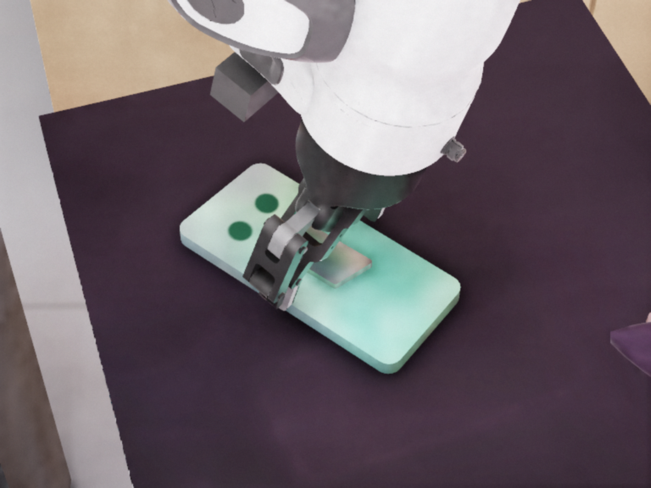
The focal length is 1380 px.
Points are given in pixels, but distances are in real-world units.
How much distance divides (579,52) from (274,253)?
1.195 ft

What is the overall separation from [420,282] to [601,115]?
0.21 metres

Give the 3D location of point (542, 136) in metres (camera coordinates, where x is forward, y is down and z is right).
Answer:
(0.967, -0.075, 0.153)

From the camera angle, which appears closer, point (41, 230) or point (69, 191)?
point (69, 191)

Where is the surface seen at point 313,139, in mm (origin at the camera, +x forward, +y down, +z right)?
(736, -56, -7)

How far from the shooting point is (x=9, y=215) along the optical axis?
1522 millimetres

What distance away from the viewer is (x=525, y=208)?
3.034 feet

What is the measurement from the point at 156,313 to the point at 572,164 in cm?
30.6

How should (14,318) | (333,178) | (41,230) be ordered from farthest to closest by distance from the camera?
(41,230), (14,318), (333,178)

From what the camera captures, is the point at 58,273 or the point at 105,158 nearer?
the point at 105,158

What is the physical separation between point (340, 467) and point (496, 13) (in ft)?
1.00

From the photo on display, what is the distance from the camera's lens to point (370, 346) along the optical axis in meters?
0.84

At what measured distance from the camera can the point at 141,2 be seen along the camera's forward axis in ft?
4.37

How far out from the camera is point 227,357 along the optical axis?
848mm

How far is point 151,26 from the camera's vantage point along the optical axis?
1357mm

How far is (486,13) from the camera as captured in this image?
613mm

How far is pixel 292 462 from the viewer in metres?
0.80
